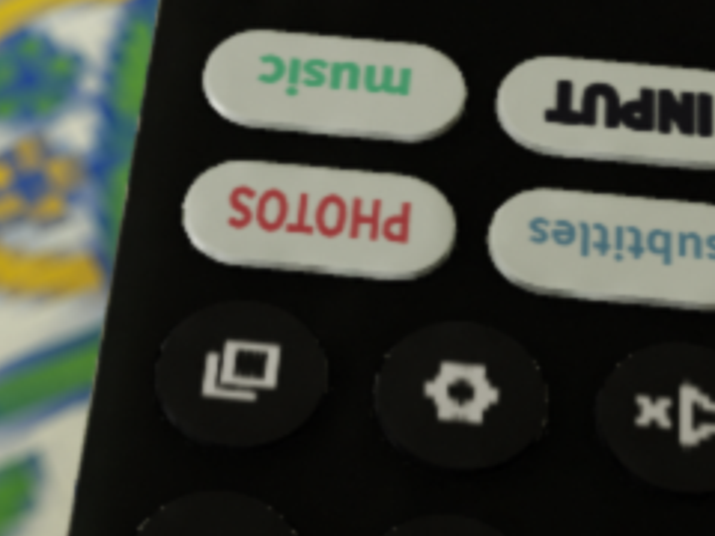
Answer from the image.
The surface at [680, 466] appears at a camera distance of 11.3 cm.
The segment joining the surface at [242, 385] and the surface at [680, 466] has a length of 2.2 cm.
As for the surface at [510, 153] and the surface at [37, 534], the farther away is the surface at [37, 534].
